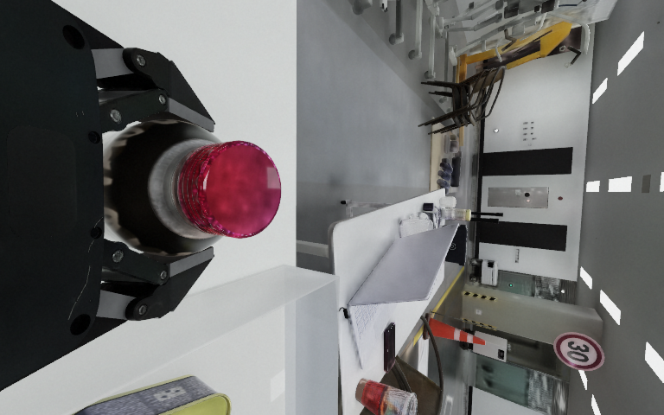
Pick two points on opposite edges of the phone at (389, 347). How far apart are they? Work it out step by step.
Real size: about 16.8 cm
Edges: (389, 324), (389, 371)
Size in pixels = 371 - 324 = 47 px
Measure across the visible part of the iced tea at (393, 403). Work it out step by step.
Real size: about 17.2 cm
Edges: (355, 392), (416, 410)
Size in pixels = sqrt((416 - 355)^2 + (410 - 392)^2) = 64 px
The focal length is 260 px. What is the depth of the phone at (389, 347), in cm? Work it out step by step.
Depth = focal length * real size / size in pixels = 260 * 16.8 / 47 = 92.9 cm
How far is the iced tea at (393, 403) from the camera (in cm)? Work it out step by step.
Depth = focal length * real size / size in pixels = 260 * 17.2 / 64 = 69.9 cm
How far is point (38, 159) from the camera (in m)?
0.054
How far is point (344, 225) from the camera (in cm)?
65.9
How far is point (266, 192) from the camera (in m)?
0.107
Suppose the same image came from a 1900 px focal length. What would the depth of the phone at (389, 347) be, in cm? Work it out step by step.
Depth = focal length * real size / size in pixels = 1900 * 16.8 / 47 = 679.1 cm
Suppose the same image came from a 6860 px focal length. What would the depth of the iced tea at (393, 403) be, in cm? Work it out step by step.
Depth = focal length * real size / size in pixels = 6860 * 17.2 / 64 = 1843.6 cm
